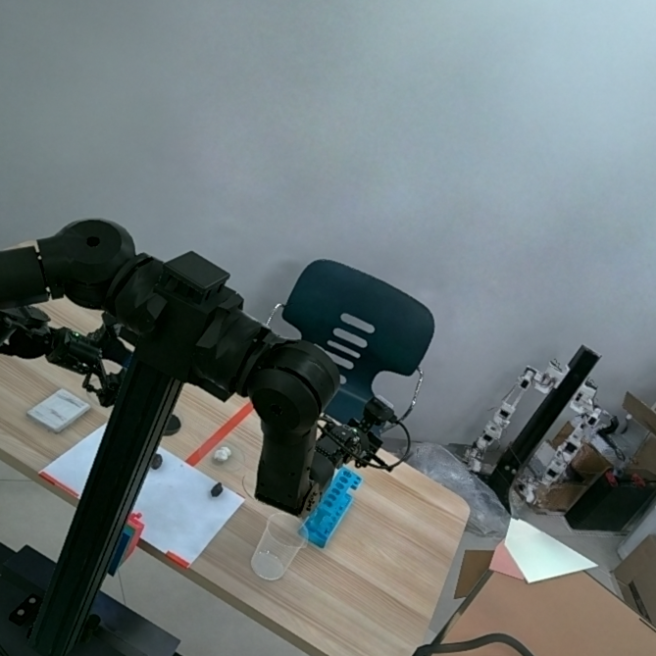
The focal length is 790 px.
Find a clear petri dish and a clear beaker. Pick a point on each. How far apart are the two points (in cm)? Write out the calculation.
Clear petri dish: pixel (206, 454), depth ≈ 154.2 cm
Clear beaker: pixel (276, 545), depth ≈ 132.2 cm
Gap across the image ≈ 21.2 cm
Depth gap = 154.2 - 132.2 = 22.0 cm
Total distance = √(gap across the image² + depth gap²) = √(21.2² + 22.0²) = 30.6 cm
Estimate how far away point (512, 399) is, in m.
3.248
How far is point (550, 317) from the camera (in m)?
3.015
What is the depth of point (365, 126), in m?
2.262
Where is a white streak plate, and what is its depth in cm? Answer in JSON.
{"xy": [72, 409], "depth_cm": 146.3}
